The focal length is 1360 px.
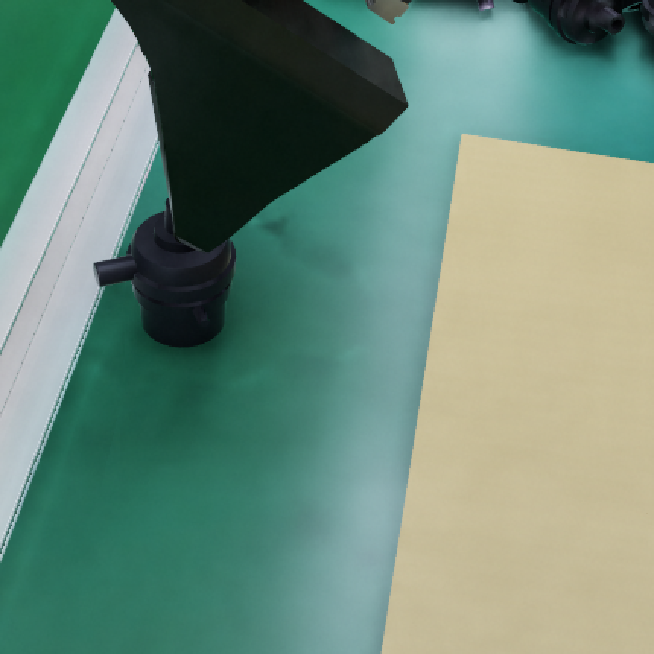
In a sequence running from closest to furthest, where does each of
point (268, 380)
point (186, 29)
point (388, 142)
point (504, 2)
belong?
1. point (186, 29)
2. point (268, 380)
3. point (388, 142)
4. point (504, 2)

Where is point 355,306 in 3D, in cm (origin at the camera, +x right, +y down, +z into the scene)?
(1.0, -0.7, 47.3)

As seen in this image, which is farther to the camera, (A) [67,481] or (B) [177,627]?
(A) [67,481]

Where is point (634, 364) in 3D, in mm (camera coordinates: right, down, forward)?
(103, 12, 455)

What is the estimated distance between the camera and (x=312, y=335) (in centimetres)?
46.2

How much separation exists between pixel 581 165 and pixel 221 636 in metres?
0.25

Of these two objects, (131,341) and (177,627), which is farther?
(131,341)

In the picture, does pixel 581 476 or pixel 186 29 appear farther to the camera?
pixel 581 476

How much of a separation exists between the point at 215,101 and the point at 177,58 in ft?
0.06

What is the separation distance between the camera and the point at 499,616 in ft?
1.25

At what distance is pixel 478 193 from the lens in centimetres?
51.6

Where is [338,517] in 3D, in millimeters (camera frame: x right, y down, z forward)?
(3, 57, 407)

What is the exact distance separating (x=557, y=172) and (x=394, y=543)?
0.19 m

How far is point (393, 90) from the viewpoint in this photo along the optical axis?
13.21 inches

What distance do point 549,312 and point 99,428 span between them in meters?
0.16

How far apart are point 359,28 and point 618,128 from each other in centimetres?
12.5

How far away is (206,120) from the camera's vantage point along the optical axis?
0.34 metres

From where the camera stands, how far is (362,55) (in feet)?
1.11

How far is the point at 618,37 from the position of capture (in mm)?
607

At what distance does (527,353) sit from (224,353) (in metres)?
0.10

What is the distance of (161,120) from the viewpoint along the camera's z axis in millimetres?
345

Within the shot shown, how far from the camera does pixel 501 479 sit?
1.365 ft

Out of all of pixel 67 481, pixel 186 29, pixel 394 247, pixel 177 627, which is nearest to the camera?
pixel 186 29
